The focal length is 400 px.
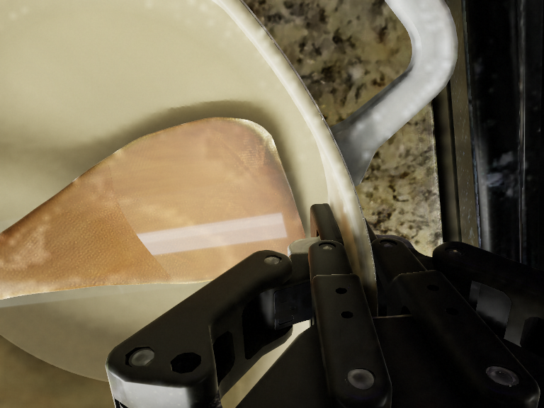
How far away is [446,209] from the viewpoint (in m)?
0.256

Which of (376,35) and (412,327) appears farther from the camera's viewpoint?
(376,35)

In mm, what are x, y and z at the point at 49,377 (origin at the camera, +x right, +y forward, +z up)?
(-130, 234, -101)

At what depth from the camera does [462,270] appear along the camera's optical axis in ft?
0.376

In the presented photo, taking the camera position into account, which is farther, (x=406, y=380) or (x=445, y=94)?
(x=445, y=94)

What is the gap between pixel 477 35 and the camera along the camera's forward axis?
0.168 meters

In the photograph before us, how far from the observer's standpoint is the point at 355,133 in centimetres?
9.1

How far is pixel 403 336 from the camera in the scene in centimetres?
9.1

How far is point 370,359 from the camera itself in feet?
0.246

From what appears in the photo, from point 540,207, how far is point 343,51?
13.1 centimetres

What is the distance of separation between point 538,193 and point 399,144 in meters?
0.079

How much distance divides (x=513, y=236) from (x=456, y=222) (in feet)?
0.148

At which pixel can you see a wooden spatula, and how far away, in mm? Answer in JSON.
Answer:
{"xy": [53, 233], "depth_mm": 182}

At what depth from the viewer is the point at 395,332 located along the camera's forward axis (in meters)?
0.093

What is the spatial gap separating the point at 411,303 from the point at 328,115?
0.167m

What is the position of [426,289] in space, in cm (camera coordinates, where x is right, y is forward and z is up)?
(3.7, 9.7, -2.1)

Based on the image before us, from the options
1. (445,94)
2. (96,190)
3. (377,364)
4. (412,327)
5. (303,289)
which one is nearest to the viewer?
(377,364)

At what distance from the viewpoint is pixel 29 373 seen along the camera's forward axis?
0.759 feet
